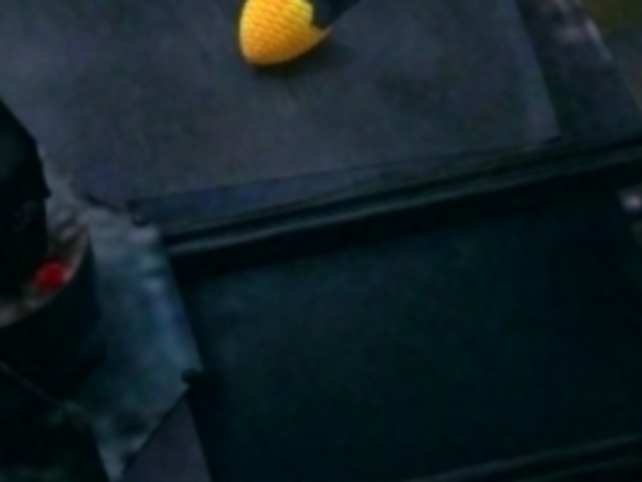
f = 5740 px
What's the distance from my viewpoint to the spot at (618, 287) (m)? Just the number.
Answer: 2.53
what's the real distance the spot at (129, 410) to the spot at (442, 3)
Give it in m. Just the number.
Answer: 0.30
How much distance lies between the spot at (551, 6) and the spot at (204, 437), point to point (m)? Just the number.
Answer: 0.30
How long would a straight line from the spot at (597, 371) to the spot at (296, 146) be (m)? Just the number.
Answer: 0.19
